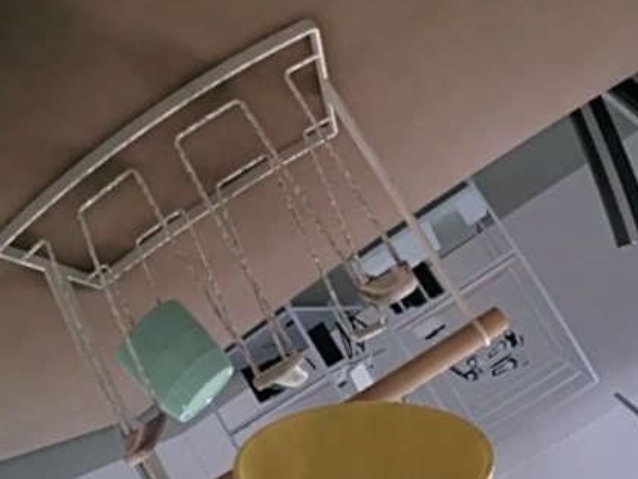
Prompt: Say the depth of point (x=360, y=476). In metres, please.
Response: Estimated at 0.152m.

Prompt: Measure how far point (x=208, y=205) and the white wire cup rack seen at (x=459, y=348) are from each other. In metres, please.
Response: My estimate is 0.156m.

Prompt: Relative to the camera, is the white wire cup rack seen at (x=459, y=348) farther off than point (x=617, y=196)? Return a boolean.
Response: false

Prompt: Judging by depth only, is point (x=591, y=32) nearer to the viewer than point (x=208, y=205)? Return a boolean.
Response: false

